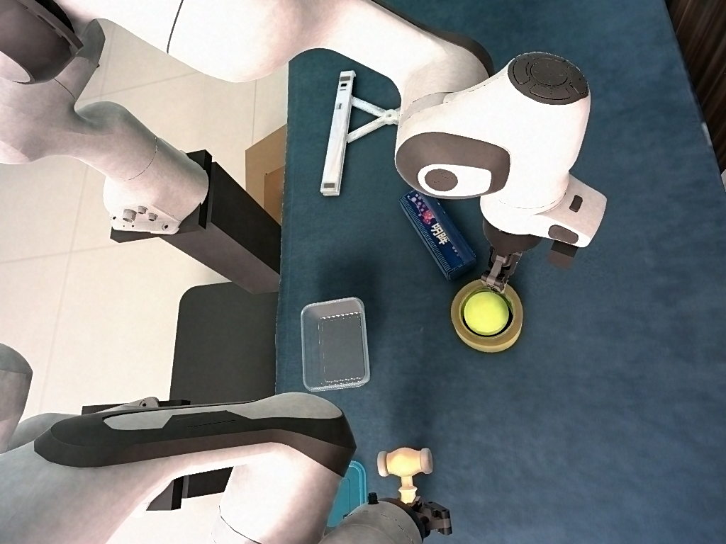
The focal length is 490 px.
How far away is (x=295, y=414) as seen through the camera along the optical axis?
408mm

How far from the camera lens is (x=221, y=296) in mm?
1573

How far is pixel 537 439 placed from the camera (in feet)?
2.26

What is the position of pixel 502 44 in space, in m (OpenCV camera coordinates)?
(0.263, -0.430, 0.921)

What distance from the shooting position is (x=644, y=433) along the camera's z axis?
2.153 feet

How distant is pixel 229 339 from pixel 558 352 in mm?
1066

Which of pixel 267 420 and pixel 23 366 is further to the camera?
pixel 23 366

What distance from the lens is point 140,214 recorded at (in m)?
0.92

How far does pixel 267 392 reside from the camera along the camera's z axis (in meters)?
1.42

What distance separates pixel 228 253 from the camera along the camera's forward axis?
3.672 ft

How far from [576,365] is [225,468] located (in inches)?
25.53

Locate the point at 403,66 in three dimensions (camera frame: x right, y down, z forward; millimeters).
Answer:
(43, -217, 516)

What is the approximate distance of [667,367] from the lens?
0.67 meters

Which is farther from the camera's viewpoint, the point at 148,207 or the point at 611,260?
the point at 148,207

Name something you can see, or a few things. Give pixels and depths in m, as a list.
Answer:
- dark blue case (444,239): 0.785 m
- clear plastic box (324,348): 0.812 m
- bright yellow ball (485,312): 0.701 m
- light orange toy hammer (404,463): 0.666 m
- white folding laptop stand (335,141): 0.925 m

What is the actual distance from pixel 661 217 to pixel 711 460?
0.34 m

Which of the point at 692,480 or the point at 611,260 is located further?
the point at 611,260

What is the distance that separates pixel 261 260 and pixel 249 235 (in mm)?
78
